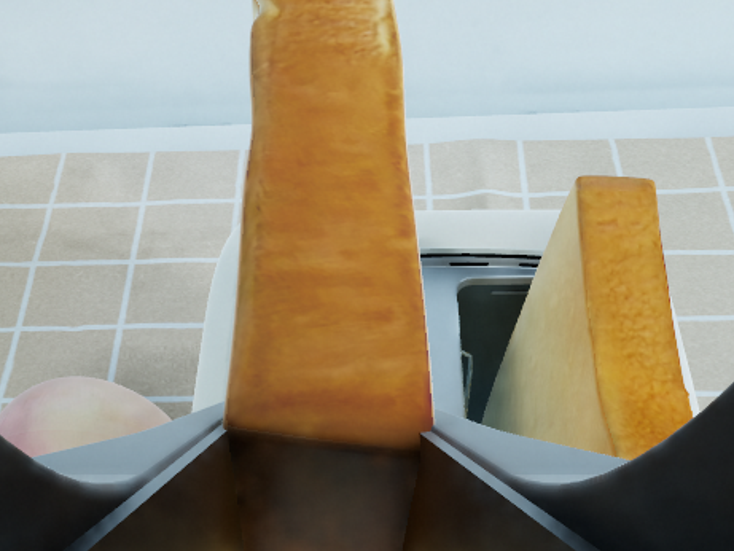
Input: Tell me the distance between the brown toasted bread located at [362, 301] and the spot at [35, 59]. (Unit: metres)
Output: Roughly 0.478 m.
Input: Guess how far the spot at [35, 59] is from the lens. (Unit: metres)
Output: 0.530 m or so.
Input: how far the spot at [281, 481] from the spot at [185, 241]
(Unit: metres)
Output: My estimate is 0.425 m.
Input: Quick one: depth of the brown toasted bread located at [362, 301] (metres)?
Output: The brown toasted bread located at [362, 301] sits about 0.097 m away.
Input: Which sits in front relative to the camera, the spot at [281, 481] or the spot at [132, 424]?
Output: That would be the spot at [281, 481].
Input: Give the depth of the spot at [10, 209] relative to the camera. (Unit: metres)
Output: About 0.525 m from the camera.
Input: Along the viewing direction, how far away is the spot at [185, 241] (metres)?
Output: It's roughly 0.508 m from the lens.
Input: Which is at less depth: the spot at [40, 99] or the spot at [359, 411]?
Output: Going with the spot at [359, 411].
